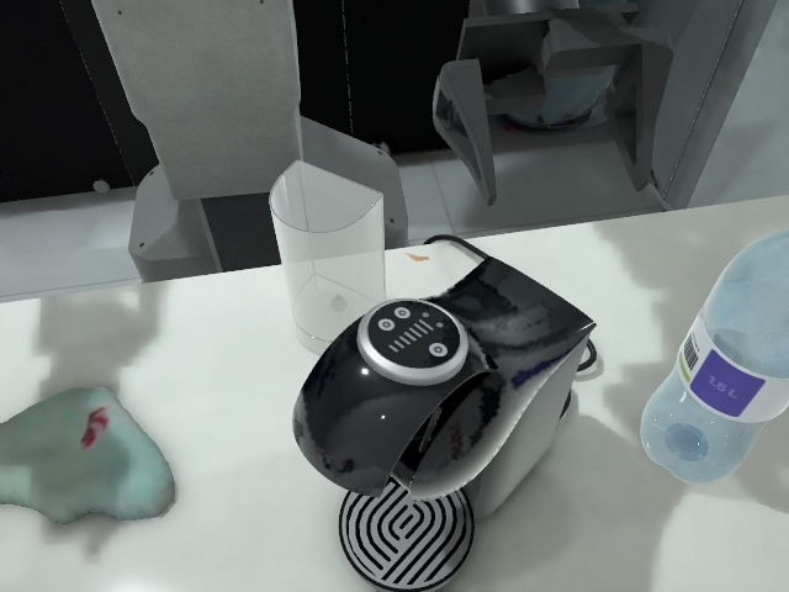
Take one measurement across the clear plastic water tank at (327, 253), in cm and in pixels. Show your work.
Physical span ≈ 9.1 cm
Endpoints: (282, 263), (384, 242)
Apparent span = √((384 - 282)² + (263 - 242)²) = 104 px
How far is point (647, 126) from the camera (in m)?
0.403
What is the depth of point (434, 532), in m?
0.555
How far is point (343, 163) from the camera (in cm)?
122.2
